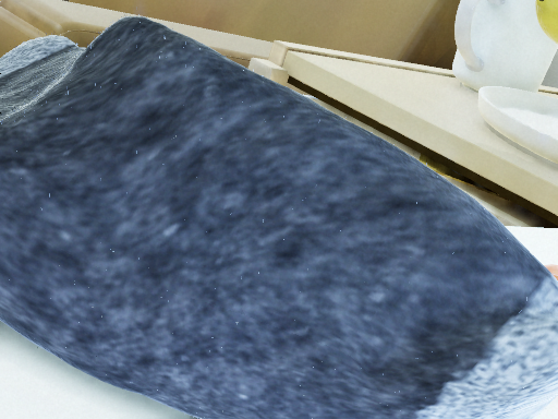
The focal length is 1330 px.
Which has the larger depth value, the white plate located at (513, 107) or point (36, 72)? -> The white plate located at (513, 107), I'd say.
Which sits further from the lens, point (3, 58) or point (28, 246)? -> point (3, 58)
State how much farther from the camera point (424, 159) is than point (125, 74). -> Estimated 699 mm.
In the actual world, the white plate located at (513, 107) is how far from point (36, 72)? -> My estimate is 837 mm.
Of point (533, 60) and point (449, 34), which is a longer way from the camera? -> My answer is point (449, 34).
